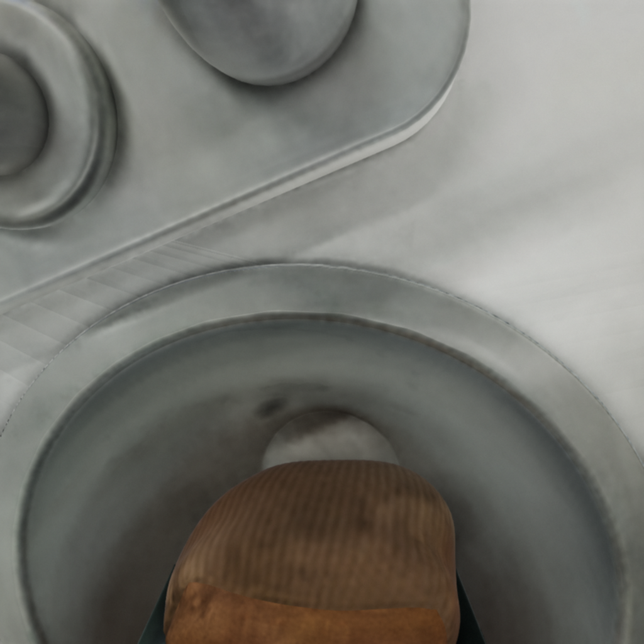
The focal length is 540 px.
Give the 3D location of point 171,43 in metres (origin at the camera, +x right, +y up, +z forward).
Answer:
(-0.025, 0.046, 0.090)

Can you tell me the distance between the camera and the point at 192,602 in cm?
10.9

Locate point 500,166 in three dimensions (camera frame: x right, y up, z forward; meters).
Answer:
(0.034, 0.030, 0.104)

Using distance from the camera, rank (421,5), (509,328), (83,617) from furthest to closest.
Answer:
(83,617) > (509,328) > (421,5)

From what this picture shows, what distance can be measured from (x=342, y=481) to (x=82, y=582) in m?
0.09

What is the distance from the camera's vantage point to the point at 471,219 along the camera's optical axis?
10.7 centimetres

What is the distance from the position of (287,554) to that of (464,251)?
7.0 cm

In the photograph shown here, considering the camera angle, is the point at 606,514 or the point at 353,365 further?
the point at 353,365

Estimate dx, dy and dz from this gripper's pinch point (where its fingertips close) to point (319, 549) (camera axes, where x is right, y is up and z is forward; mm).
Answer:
(1, 24, -36)

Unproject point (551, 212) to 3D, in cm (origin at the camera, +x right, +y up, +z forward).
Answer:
(4.4, 2.1, 10.5)

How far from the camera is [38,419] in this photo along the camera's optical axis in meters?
0.12

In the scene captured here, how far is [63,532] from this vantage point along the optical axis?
15.0cm

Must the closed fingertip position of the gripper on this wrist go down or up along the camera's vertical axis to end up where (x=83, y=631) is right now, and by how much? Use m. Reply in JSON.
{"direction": "down", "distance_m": 0.018}

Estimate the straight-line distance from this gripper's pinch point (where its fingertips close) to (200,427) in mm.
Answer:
62

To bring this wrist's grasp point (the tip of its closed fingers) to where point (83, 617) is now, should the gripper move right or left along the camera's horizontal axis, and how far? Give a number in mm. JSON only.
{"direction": "left", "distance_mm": 67}

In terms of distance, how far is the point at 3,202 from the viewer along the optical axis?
0.09 m

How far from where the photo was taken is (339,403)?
18.4cm

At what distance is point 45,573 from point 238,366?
75 millimetres

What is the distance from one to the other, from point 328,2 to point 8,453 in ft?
0.39

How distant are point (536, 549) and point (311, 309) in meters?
0.10

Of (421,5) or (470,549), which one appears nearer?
(421,5)

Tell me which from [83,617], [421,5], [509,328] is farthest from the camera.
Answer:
[83,617]

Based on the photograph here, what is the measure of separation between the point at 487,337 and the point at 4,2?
0.334 feet

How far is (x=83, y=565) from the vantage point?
158mm

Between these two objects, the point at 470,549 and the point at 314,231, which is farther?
the point at 470,549

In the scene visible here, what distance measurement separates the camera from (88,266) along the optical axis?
4.01 inches

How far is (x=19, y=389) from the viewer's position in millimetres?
128
